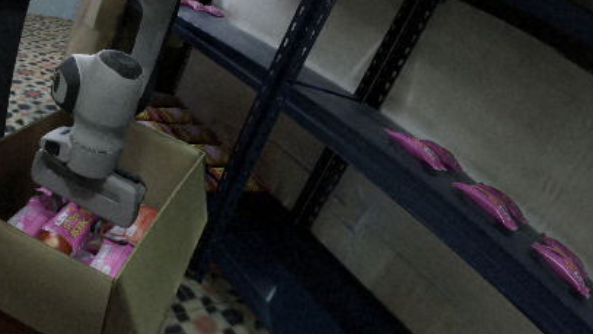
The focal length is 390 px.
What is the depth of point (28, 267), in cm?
42.0
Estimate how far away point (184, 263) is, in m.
0.698
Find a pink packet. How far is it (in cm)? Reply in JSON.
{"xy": [413, 146], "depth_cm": 67.3}
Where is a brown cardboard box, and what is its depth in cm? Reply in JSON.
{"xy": [21, 292], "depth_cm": 43.7}
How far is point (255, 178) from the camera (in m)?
1.265
